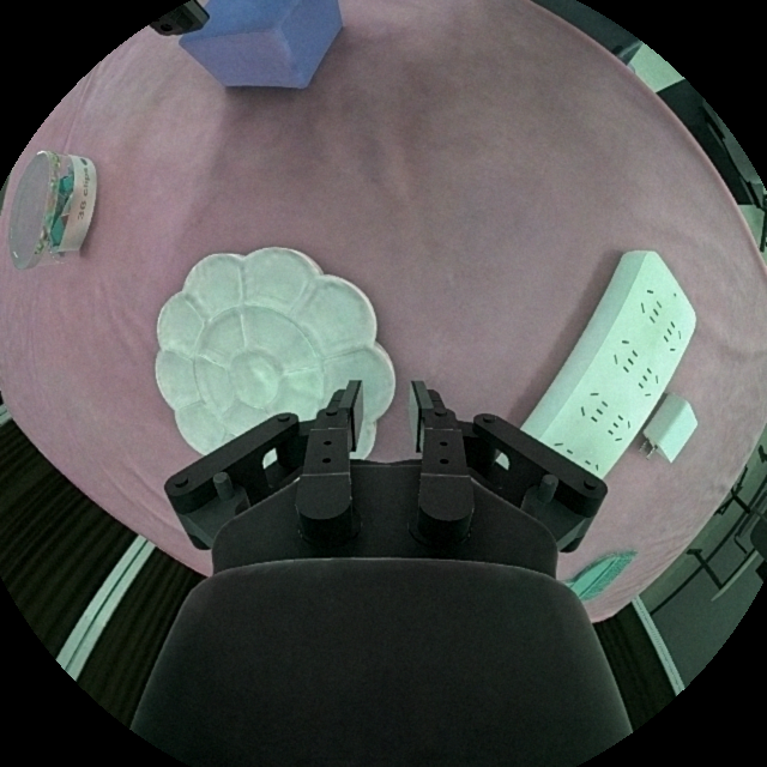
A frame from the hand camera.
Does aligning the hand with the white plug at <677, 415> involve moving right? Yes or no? Yes.
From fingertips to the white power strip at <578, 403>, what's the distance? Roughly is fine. 13 centimeters.
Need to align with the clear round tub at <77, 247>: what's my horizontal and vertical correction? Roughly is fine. 28 centimeters left; 13 centimeters up.
